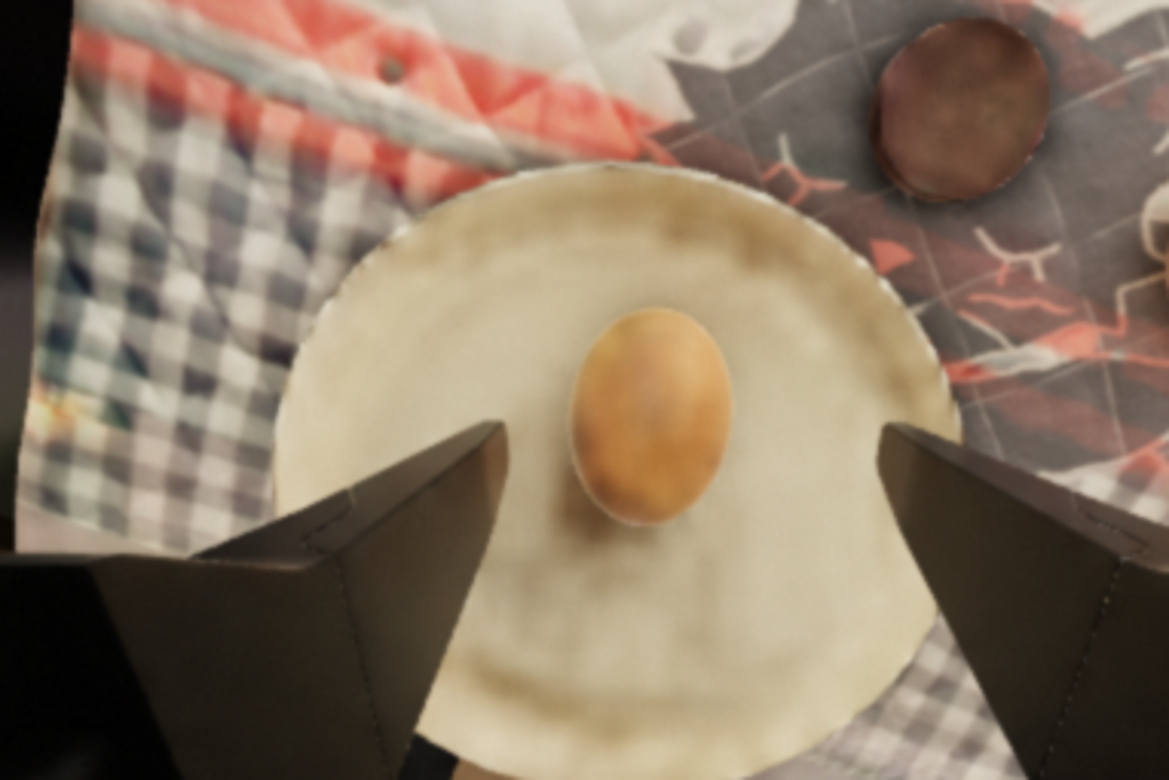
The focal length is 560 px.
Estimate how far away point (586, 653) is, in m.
0.20
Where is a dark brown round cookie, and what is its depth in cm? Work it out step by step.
Position in the image: (947, 133)
Edge pixels: (959, 19), (959, 201)
Size in pixels = 201 - 19 = 182 px
Actual size ~ 4.5 cm
Depth = focal length * actual size / size in pixels = 560 * 4.5 / 182 = 13.8 cm
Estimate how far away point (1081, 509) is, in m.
0.07
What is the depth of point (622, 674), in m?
0.20
